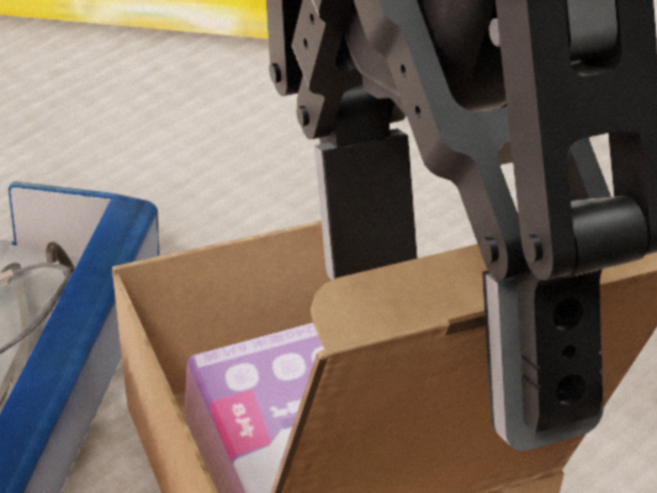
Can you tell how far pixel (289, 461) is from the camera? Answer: 35.5 centimetres
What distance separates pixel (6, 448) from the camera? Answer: 46.6 centimetres
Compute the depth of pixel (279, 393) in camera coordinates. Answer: 46.6 centimetres
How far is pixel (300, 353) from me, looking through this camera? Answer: 47.8 centimetres
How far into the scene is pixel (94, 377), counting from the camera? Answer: 50.9 centimetres
